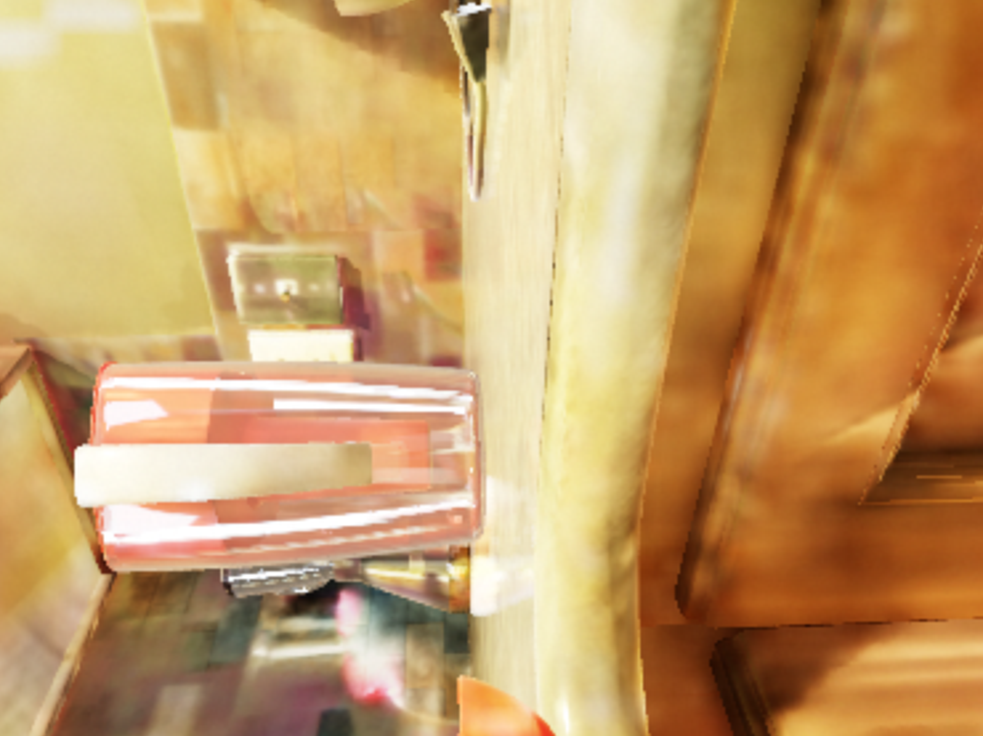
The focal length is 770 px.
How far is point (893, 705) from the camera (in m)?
0.254
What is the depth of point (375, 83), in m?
0.749
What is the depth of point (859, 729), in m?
0.247
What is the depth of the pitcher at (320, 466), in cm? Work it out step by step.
Physical size ≈ 23.2 cm
Edge pixels: (75, 466), (485, 466)
Apparent size = 485 − 75 = 410 px
Depth = focal length × physical size / apparent size = 770 × 23.2 / 410 = 43.6 cm
